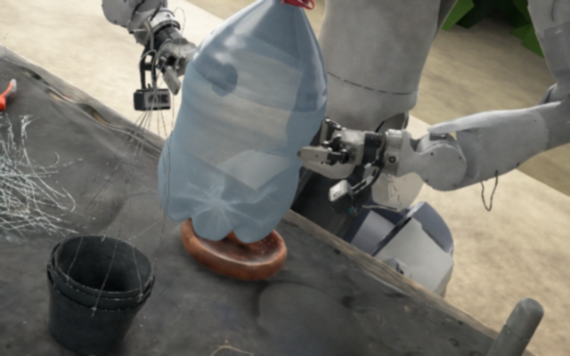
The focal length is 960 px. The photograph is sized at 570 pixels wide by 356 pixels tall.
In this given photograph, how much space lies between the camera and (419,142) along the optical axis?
162.5 cm

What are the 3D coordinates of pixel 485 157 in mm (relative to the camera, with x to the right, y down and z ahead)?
(335, -33, 1594)

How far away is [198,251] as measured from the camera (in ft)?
5.221

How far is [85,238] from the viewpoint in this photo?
1369 mm

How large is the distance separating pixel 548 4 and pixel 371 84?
35.0cm

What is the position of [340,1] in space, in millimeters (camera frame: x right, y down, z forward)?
(105, -333, 1806)

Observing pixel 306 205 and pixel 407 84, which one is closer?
pixel 407 84

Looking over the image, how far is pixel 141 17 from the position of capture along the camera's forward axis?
1680 mm

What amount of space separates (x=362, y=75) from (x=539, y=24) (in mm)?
334

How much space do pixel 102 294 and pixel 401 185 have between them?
0.912 m

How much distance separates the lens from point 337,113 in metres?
1.829

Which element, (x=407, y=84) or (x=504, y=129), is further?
(x=407, y=84)

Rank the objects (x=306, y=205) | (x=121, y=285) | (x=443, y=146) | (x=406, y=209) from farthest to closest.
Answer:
(x=406, y=209) → (x=306, y=205) → (x=443, y=146) → (x=121, y=285)

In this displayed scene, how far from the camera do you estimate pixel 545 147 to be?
1.651 meters

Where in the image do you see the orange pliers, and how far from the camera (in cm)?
[12, 89], 191.2 cm

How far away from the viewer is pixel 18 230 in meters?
1.501

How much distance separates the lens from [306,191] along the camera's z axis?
7.443ft

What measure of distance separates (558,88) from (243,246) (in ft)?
2.066

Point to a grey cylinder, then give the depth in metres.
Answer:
(510,331), 1.457 metres
